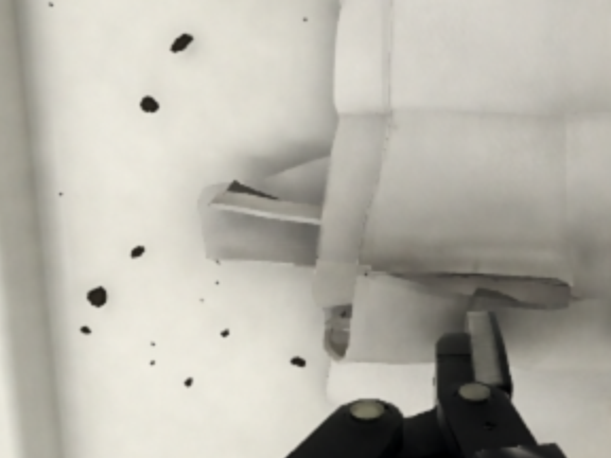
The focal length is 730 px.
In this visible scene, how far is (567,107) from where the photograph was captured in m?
0.19

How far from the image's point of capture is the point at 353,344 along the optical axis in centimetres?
17.5

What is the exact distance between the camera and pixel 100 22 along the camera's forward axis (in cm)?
21.8

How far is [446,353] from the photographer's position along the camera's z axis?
148 mm

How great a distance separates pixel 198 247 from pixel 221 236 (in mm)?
38

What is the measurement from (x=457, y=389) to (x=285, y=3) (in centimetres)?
13.0

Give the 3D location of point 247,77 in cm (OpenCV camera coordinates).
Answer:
(-1.6, -4.4, 21.7)

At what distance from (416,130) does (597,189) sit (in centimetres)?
4.9

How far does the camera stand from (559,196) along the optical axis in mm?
179

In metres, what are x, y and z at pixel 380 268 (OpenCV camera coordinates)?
(0.018, 0.009, 0.170)

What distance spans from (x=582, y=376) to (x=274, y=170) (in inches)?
4.37

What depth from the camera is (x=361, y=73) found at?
0.641 feet

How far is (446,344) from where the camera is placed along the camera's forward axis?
0.499ft

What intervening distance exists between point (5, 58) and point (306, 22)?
82 mm

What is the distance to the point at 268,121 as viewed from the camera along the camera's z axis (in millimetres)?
219

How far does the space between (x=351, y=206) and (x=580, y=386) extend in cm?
9.2

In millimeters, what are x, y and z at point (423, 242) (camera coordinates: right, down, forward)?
(28, 3, 171)

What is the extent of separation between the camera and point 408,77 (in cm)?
19.0
